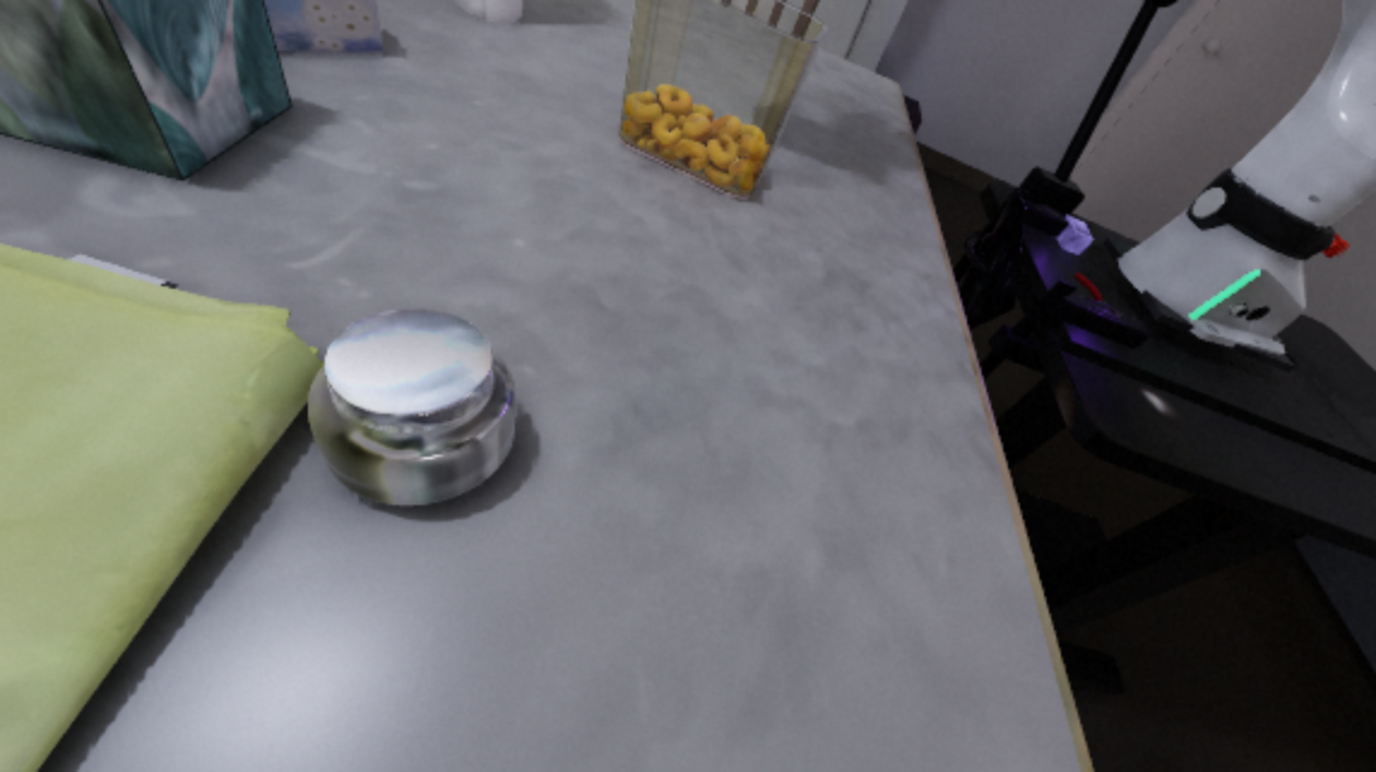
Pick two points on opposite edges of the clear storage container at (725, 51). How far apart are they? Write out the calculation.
True size ~ 15.0 cm
Edge pixels: (630, 39), (791, 111)
Size in the image = sqrt((791 - 630)**2 + (111 - 39)**2) = 176 px
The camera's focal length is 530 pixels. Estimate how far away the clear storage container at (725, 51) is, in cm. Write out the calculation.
Distance from the camera = focal length * true size / size in the image = 530 * 15.0 / 176 = 45.2 cm
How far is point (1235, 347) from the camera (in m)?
0.633
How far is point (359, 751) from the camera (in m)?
0.185
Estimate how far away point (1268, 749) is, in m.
1.232
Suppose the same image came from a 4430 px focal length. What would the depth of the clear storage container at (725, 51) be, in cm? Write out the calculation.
Distance from the camera = focal length * true size / size in the image = 4430 * 15.0 / 176 = 377.6 cm
